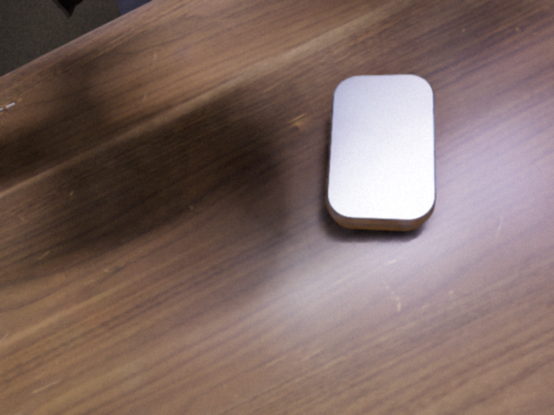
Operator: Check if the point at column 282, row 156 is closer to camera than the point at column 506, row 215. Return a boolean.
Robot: False
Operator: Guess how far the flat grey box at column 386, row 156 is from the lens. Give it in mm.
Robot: About 242 mm from the camera.
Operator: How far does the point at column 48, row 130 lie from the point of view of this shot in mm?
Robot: Estimated at 323 mm.
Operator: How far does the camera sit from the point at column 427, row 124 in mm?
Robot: It's roughly 244 mm from the lens.
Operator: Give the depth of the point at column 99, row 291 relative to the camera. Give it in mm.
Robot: That's 273 mm.
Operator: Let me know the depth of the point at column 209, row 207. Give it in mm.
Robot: Somewhere near 278 mm.
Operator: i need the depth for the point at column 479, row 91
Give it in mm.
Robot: 269 mm from the camera.
